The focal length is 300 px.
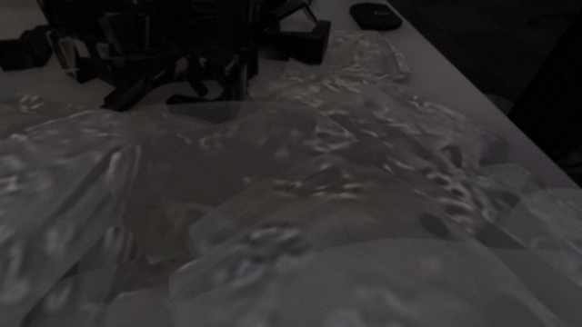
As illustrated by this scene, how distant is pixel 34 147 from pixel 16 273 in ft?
0.247

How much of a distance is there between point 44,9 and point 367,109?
36.0 cm

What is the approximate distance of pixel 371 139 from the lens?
5.54 inches

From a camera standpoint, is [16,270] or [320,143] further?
[320,143]

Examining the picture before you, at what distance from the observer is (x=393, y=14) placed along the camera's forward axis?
0.386 m

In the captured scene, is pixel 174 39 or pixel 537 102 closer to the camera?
pixel 174 39

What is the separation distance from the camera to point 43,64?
0.935ft

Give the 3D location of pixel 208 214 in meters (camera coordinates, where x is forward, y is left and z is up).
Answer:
(0.108, 0.030, -0.019)

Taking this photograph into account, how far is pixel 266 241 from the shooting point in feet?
0.311

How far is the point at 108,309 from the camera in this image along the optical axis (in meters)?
0.119

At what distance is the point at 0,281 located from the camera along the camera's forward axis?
0.357 ft

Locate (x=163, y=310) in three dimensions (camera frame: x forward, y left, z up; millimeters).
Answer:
(118, 51, -59)

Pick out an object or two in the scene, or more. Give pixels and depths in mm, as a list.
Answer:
- bracket (307, 45): 278 mm

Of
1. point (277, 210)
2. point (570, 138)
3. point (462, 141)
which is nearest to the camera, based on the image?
point (277, 210)

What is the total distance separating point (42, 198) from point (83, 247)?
0.108 ft

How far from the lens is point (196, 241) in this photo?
3.97 inches

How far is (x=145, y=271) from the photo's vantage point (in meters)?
0.133

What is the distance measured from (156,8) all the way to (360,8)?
27.2cm
